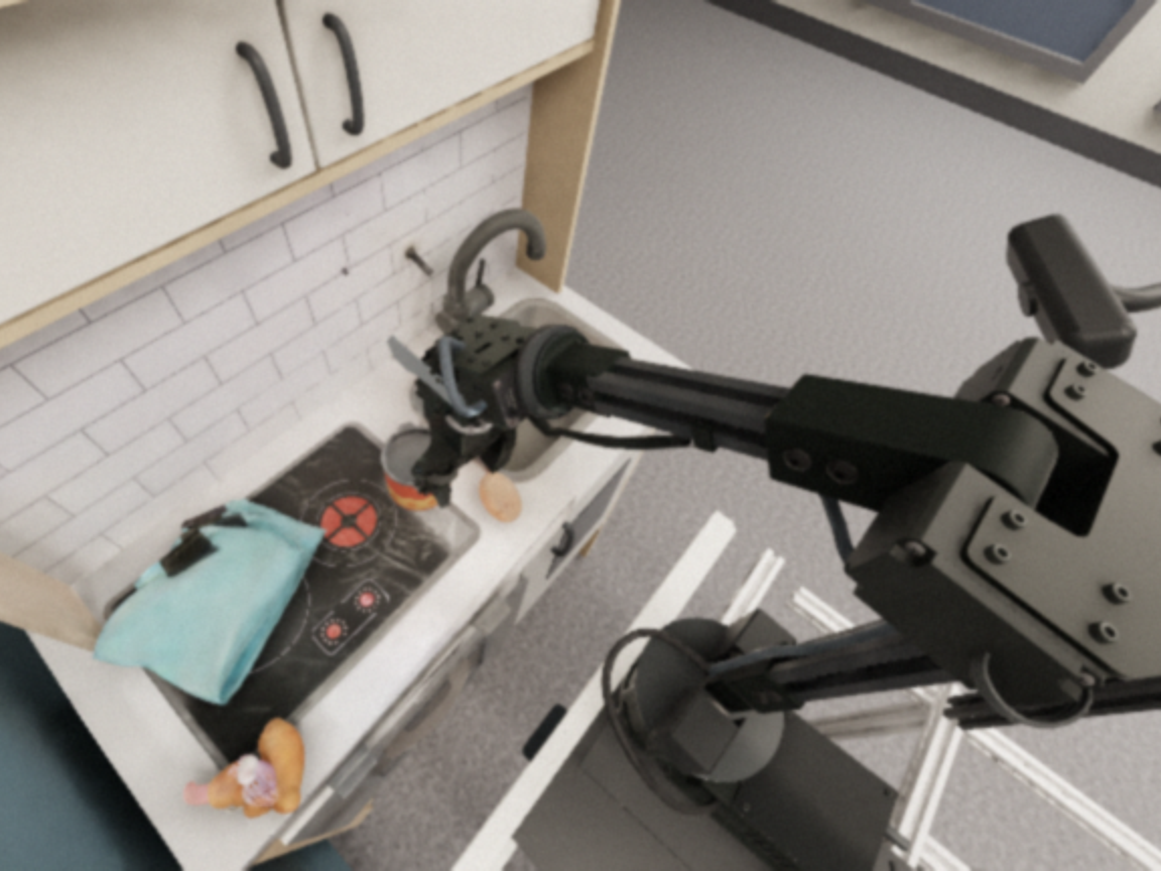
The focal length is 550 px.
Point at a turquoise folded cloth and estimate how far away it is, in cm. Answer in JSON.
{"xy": [216, 626], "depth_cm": 45.8}
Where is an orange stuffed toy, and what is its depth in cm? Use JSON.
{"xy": [281, 744], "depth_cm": 41.0}
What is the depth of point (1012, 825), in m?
1.002
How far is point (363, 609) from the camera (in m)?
0.490
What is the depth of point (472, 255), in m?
0.574
